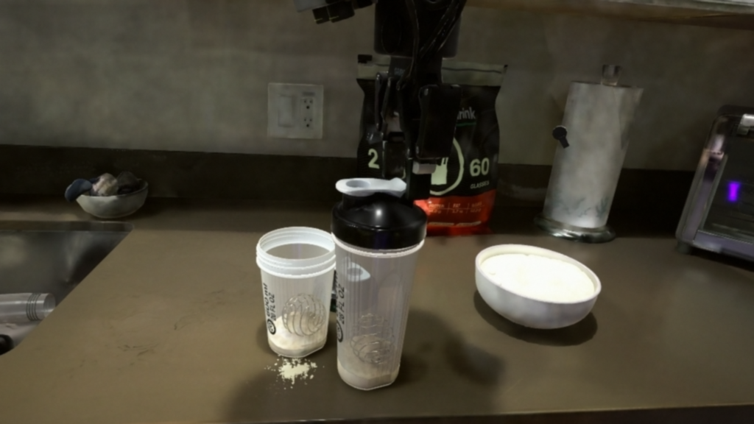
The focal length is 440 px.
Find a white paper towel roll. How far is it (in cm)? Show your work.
Location: (597, 116)
Edge pixels: (576, 225), (607, 84)
Apparent size = sqrt((607 - 576)^2 + (225 - 84)^2) = 144 px
Actual size: about 27.6 cm
Distance from the camera = focal length * actual size / apparent size = 440 * 27.6 / 144 = 84.3 cm
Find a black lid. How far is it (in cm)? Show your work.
Location: (359, 218)
Edge pixels: (331, 213), (426, 213)
Apparent size = 426 - 331 = 95 px
Actual size: about 9.4 cm
Distance from the camera = focal length * actual size / apparent size = 440 * 9.4 / 95 = 43.5 cm
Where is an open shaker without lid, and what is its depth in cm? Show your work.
Location: (297, 307)
Edge pixels: (296, 226), (296, 357)
Apparent size = 357 - 226 = 131 px
Actual size: about 15.3 cm
Distance from the camera = focal length * actual size / apparent size = 440 * 15.3 / 131 = 51.4 cm
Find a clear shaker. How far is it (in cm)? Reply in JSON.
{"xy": [384, 315], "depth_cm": 44.0}
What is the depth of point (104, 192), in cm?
83.5
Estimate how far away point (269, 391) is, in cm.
46.6
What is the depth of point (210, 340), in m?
0.536
